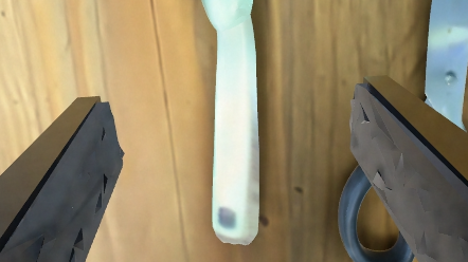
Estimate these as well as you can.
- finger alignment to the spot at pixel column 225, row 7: Left by 0.1 cm / up by 1.5 cm.
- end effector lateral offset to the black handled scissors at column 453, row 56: Right by 7.7 cm.
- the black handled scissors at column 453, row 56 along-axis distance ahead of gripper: 5.2 cm.
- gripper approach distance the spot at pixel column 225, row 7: 4.4 cm.
